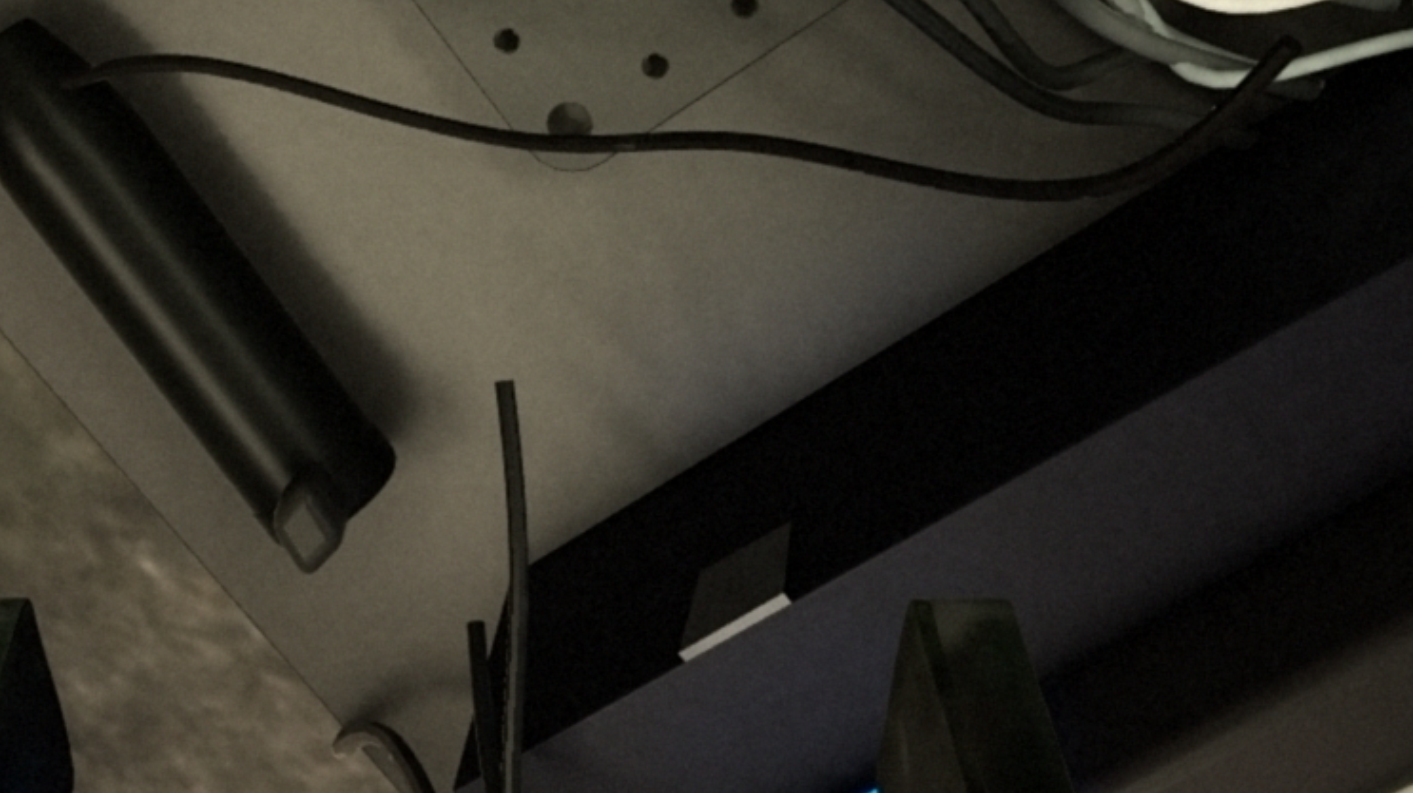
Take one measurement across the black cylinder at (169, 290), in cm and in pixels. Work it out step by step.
True span ≈ 3.8 cm
Opposite edges: (114, 333), (234, 241)
Apparent span = √((234 - 114)² + (333 - 241)²) = 151 px
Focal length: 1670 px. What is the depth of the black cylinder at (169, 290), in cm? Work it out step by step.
Distance from the camera = focal length · true span / apparent span = 1670 · 3.8 / 151 = 42.0 cm
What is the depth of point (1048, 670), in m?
0.355
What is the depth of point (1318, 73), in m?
0.390
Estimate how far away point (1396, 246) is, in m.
0.315
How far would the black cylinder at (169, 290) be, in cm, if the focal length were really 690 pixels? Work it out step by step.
Distance from the camera = focal length · true span / apparent span = 690 · 3.8 / 151 = 17.4 cm
